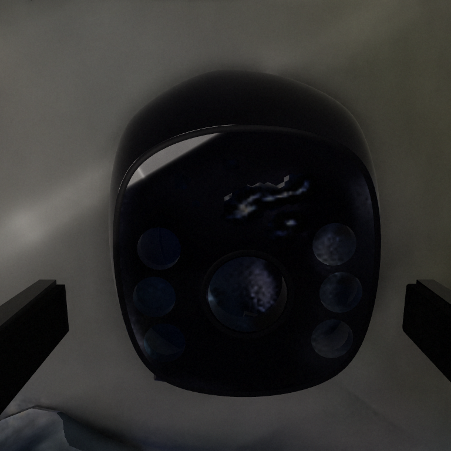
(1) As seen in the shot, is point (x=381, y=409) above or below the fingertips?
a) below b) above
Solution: a
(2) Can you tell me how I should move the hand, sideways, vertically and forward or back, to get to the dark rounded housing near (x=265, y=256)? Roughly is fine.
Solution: 1 cm right, then 1 cm up, then 1 cm forward
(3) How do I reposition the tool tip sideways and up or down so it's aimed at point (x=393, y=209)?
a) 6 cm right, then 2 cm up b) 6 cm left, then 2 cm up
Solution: a
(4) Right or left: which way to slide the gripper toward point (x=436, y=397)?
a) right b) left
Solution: a
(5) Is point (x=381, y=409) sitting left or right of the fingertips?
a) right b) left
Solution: a
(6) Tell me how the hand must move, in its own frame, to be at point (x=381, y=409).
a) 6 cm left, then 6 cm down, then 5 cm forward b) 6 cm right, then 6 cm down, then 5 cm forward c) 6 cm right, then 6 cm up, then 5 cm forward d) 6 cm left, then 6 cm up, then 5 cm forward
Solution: b
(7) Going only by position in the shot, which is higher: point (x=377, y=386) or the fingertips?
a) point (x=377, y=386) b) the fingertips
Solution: b
